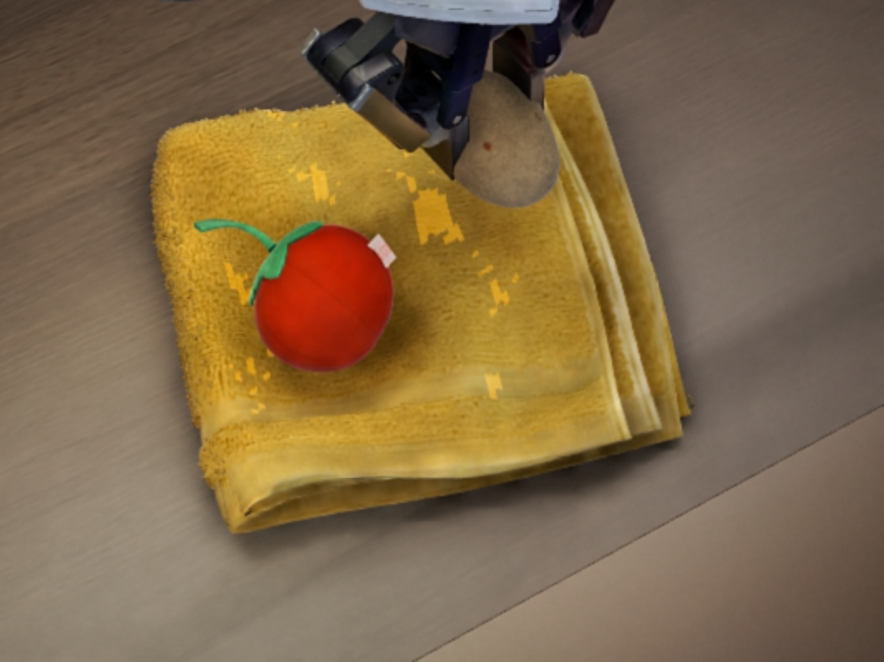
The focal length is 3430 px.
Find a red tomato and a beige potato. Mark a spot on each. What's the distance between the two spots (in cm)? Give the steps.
Red tomato: pixel (337, 292), depth ≈ 122.3 cm
Beige potato: pixel (514, 141), depth ≈ 124.4 cm
Offset in the image plane ≈ 8.5 cm
Depth offset = 124.4 - 122.3 = 2.1 cm
Distance = √(offset in the image plane² + depth offset²) = √(8.5² + 2.1²) = 8.8 cm
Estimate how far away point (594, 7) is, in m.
1.234
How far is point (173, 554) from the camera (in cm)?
124.2
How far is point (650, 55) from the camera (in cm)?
135.8
